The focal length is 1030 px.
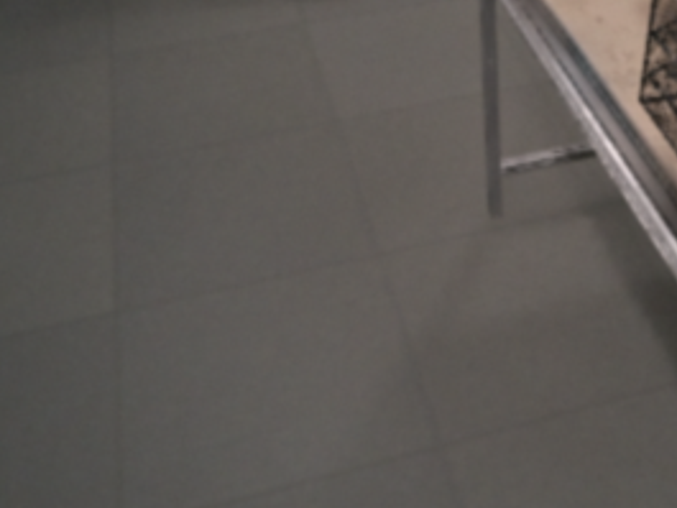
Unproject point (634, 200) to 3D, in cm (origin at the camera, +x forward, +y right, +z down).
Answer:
(147.8, 43.4, -7.8)

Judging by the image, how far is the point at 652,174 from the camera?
1.49 metres

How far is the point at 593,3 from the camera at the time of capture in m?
1.82

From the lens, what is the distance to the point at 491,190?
250.9cm

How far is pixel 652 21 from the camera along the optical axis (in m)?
1.34

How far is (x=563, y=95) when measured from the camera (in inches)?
67.67

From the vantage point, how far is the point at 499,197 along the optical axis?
2529 mm

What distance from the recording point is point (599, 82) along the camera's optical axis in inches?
66.32

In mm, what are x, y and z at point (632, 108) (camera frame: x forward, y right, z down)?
(1559, 455, -227)

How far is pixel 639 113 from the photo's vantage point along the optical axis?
60.88 inches

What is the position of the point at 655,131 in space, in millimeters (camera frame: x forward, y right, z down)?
(1507, 476, -184)

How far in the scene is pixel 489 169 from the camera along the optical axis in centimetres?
246.9

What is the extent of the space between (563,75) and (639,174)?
0.986ft
